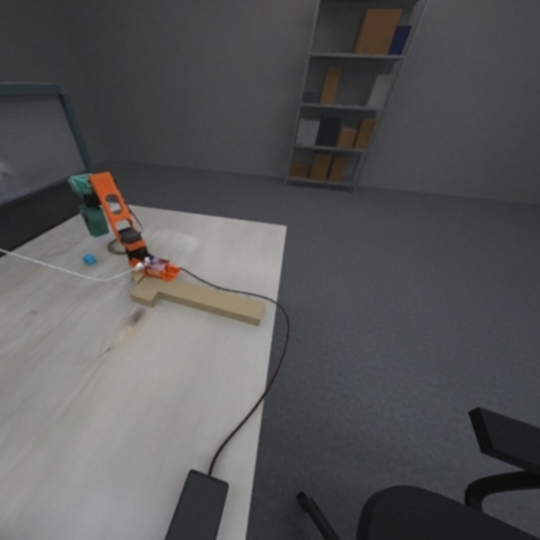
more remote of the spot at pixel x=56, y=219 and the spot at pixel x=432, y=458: The spot at pixel x=432, y=458.
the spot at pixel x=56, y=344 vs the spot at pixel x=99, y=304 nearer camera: The spot at pixel x=56, y=344.
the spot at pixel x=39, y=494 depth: 18.2cm.
